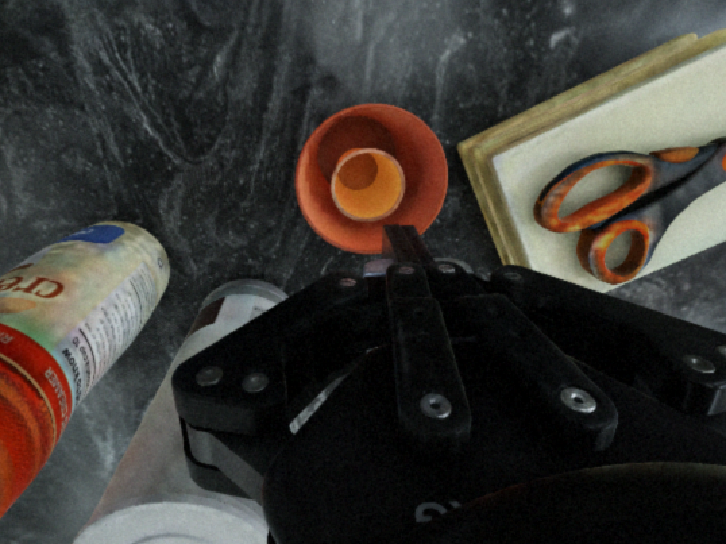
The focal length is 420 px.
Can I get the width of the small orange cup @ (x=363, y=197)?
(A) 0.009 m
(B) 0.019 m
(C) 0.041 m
(C) 0.041 m
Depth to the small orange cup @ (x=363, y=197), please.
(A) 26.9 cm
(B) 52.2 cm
(A) 26.9 cm
